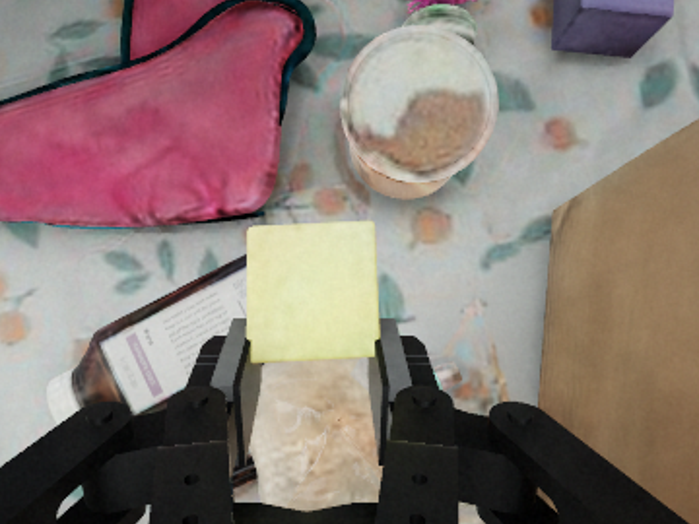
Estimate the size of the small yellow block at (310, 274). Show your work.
Physical span ≈ 3.5 cm
Endpoints: (308, 223), (314, 360)
Span in the image = √((314 − 308)² + (360 − 223)²) = 137 px
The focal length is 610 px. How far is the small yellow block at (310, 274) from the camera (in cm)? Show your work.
Depth = focal length × physical span / span in the image = 610 × 3.5 / 137 = 15.6 cm
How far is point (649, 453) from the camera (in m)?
0.219
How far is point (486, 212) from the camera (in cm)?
36.2
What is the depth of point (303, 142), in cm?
36.7
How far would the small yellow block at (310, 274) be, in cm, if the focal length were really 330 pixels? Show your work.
Depth = focal length × physical span / span in the image = 330 × 3.5 / 137 = 8.4 cm
